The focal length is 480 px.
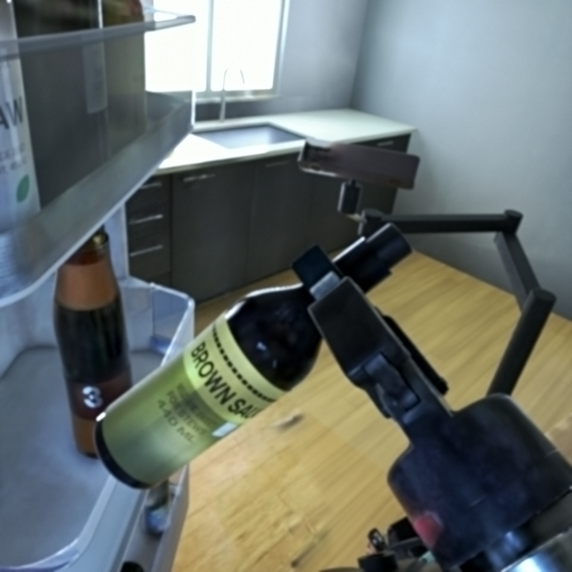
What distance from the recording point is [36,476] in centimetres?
44.8

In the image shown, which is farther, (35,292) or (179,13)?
(35,292)

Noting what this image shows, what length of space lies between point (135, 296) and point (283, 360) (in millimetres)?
345

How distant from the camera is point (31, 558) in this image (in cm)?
38.7

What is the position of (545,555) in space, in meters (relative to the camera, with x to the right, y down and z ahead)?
(0.094, 0.098, 0.176)

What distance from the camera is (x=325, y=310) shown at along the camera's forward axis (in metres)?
0.240

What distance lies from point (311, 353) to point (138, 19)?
0.233 meters

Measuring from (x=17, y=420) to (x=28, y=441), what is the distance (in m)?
0.033

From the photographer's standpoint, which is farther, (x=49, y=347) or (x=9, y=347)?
(x=49, y=347)

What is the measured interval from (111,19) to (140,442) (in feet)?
0.829

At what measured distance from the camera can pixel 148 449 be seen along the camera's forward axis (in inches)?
11.59

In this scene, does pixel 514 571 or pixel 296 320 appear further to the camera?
pixel 296 320

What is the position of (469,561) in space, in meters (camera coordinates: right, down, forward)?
(0.077, 0.115, 0.203)

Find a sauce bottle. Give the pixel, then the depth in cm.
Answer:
(138, 439), 29.4 cm

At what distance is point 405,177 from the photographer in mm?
678

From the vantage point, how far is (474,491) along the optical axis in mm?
197

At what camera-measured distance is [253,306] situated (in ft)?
0.936

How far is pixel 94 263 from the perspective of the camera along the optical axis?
377mm
